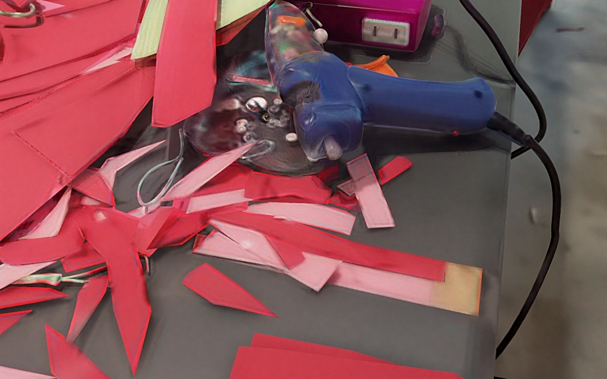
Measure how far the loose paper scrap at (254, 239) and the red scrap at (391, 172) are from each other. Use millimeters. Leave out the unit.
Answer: 78
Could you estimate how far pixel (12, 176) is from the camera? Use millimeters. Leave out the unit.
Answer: 286
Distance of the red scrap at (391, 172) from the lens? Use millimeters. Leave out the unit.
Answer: 288
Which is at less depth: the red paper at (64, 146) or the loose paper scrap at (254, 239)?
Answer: loose paper scrap
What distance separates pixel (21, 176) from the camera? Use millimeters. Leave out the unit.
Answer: 286
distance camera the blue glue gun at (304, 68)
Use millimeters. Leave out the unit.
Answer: 282
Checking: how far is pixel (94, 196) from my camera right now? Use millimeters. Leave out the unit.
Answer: 282
